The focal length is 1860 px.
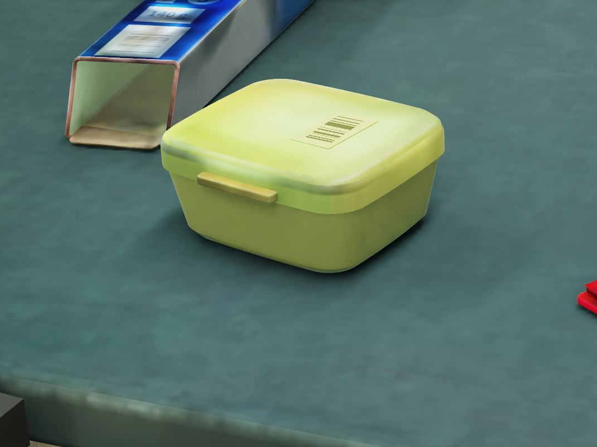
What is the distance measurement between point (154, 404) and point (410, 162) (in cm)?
14.1

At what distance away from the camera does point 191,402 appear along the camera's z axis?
2.041ft

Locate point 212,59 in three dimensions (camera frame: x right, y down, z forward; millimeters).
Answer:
(-39, -74, 839)

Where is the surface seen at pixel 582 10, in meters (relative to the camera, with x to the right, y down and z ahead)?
(0.143, -0.107, 0.936)

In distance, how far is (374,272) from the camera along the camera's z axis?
27.42 inches

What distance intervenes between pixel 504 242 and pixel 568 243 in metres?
0.024

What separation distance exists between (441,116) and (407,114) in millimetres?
113

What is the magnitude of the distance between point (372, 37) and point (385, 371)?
32.1 centimetres

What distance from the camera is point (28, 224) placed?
751mm

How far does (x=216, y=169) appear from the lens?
2.285ft

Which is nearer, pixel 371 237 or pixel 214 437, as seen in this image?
pixel 214 437

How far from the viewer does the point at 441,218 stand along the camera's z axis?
0.734 metres

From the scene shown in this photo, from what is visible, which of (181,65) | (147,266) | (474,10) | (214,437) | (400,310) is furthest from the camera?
(474,10)

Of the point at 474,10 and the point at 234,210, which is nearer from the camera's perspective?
the point at 234,210

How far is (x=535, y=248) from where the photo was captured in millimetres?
706

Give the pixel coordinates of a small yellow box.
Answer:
[267, 142]

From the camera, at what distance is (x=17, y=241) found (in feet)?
2.421

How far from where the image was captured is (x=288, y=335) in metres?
0.658
